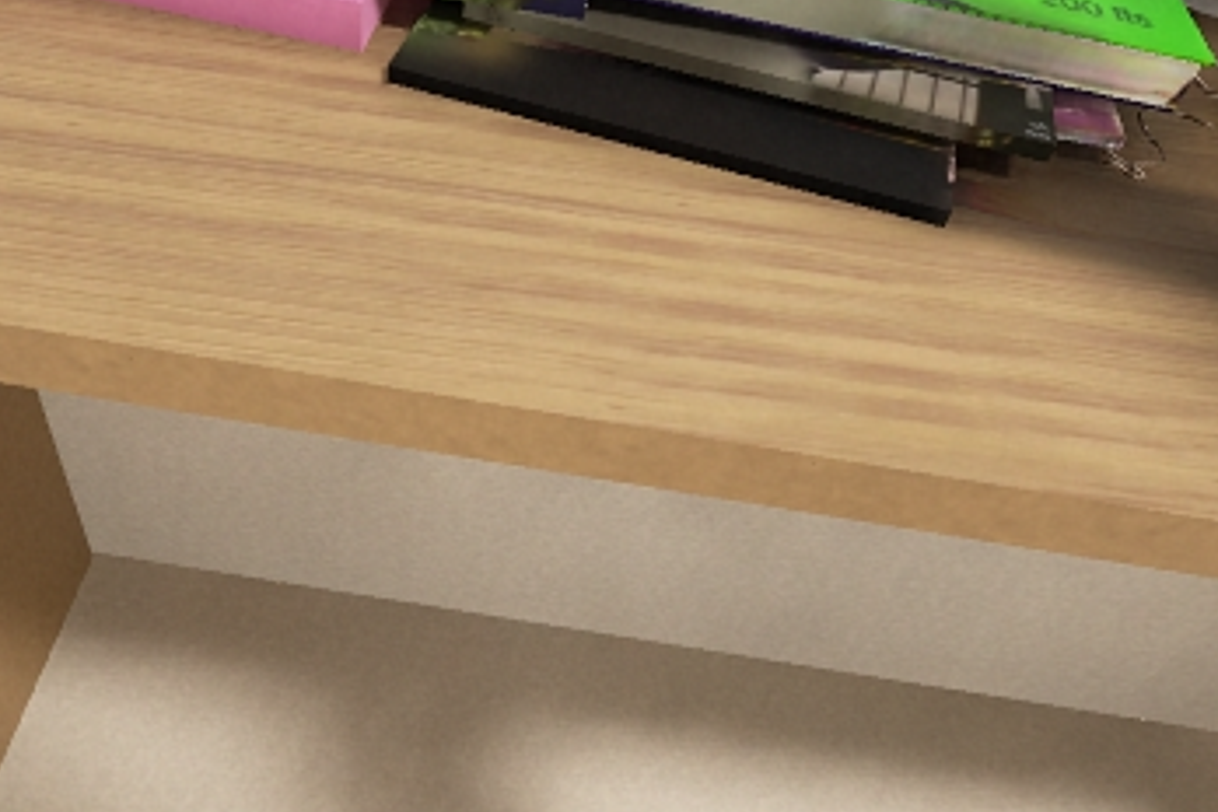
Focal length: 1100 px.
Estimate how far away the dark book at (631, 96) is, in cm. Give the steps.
True size ≈ 14.5 cm
Opposite edges: (406, 36), (951, 182)
Size in pixels = √((951 − 406)² + (182 − 36)²) = 564 px
Depth = focal length × true size / size in pixels = 1100 × 14.5 / 564 = 28.3 cm
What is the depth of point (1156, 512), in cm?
22.1
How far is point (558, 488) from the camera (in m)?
0.905
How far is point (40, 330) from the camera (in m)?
0.219
